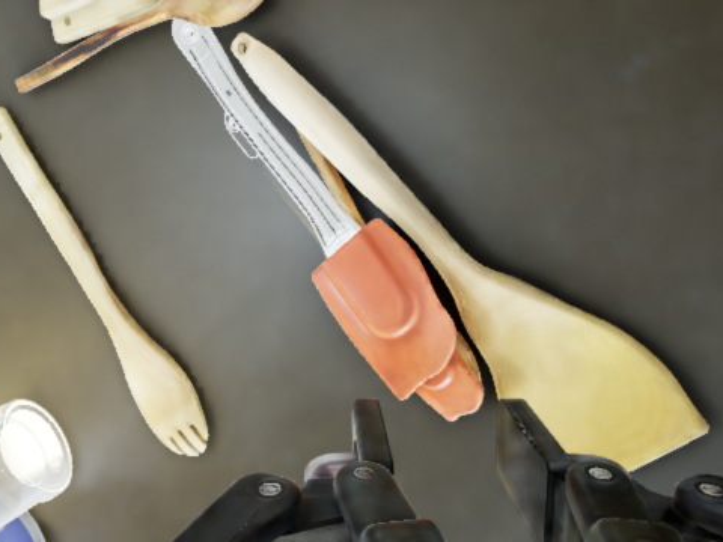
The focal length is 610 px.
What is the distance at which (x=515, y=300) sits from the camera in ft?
1.02

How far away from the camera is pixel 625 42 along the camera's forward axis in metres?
0.28

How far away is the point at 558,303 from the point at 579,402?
0.178 feet

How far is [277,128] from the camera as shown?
35.7cm

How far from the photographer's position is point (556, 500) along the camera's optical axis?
131 millimetres

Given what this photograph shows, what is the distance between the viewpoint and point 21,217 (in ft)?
1.52

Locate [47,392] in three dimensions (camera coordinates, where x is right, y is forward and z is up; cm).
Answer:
(-26.8, 50.3, -10.4)

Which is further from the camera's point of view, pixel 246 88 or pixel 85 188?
pixel 85 188

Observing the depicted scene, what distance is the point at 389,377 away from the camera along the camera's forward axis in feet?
1.07

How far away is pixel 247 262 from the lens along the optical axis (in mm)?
388

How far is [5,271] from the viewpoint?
1.603ft

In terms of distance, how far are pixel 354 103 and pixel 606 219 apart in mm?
143

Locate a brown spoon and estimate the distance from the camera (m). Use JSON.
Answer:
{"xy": [213, 18], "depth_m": 0.335}

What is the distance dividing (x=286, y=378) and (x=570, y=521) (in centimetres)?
28.8

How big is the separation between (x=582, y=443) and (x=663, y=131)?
0.518 ft

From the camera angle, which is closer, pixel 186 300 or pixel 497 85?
pixel 497 85

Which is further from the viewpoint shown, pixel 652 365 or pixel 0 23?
pixel 0 23

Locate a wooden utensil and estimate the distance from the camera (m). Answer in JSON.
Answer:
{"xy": [637, 395], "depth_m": 0.305}

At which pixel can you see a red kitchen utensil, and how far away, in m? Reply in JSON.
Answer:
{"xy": [365, 273], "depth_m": 0.321}

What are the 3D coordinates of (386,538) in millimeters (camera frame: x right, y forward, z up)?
(4, 94, -41)
